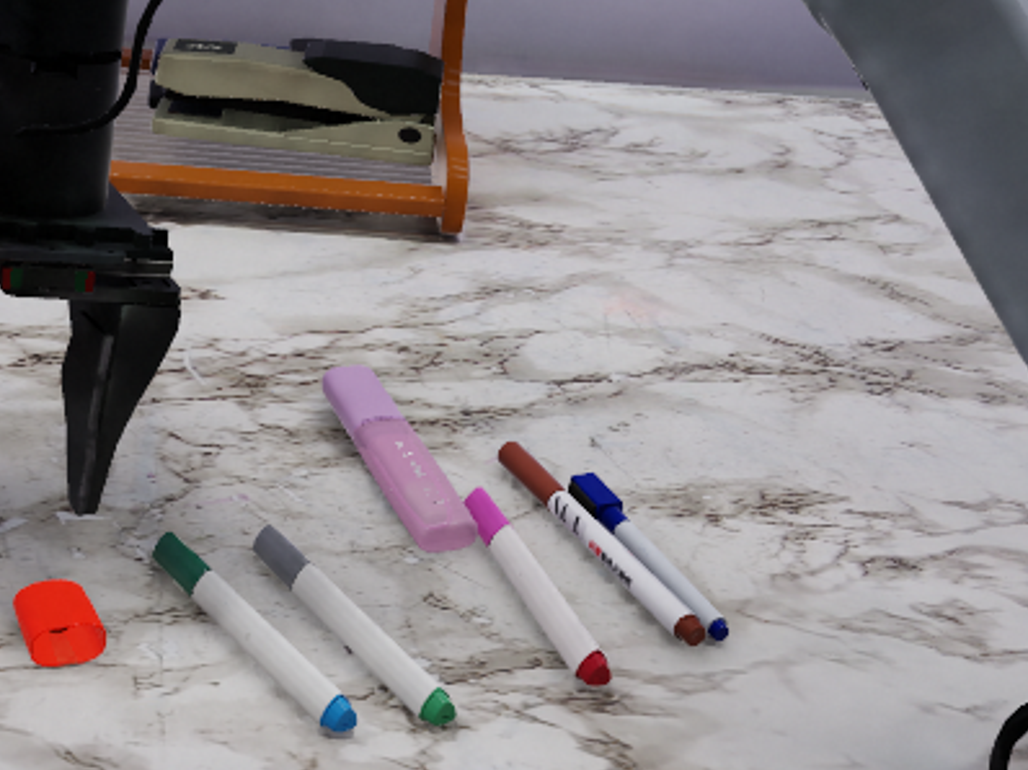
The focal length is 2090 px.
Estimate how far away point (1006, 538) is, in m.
0.870
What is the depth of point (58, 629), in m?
0.736
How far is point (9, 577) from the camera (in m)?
0.767
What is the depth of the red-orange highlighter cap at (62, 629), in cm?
76.9
